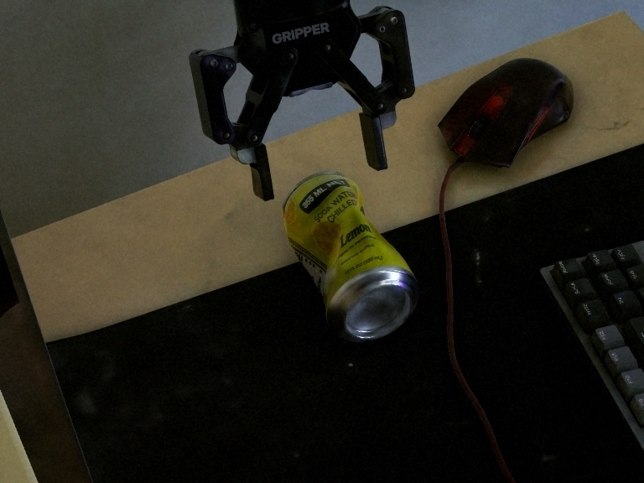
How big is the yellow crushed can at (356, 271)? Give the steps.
Real size: about 12.6 cm
Edges: (309, 176), (388, 334)
Size in pixels = sqrt((388 - 309)^2 + (334 - 176)^2) = 177 px
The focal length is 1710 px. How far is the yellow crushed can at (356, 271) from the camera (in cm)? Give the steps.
Depth = focal length * real size / size in pixels = 1710 * 12.6 / 177 = 121.7 cm
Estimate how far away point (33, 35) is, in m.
1.566
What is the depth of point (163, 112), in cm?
170.0
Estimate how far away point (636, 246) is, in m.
1.179
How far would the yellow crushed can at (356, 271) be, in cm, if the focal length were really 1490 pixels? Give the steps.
Depth = focal length * real size / size in pixels = 1490 * 12.6 / 177 = 106.1 cm
